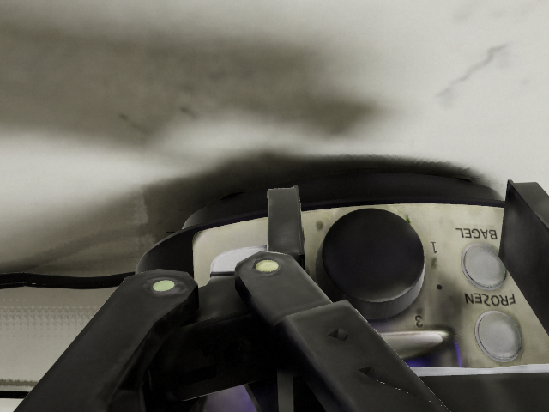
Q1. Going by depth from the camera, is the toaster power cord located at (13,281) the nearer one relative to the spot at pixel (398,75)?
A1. No

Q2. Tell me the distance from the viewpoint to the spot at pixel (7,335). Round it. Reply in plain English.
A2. It's about 34 cm away.

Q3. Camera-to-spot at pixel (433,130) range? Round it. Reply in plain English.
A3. Roughly 20 cm from the viewpoint.

